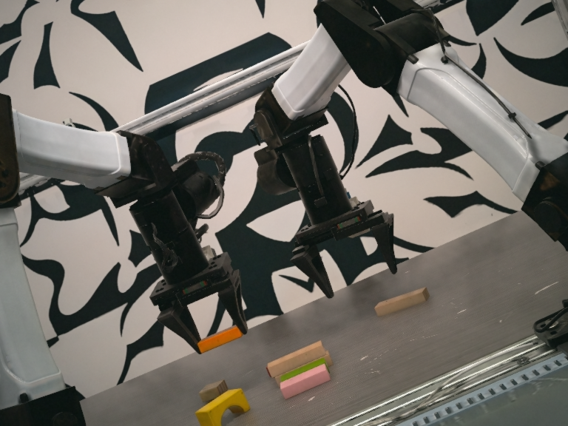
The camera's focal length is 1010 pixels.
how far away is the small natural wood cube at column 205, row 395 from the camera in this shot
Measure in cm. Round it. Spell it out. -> one hundred thirty-seven centimetres
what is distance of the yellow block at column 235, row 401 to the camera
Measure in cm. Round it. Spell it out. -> one hundred twenty-three centimetres
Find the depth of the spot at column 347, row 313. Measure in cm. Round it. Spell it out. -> one hundred fifty-three centimetres
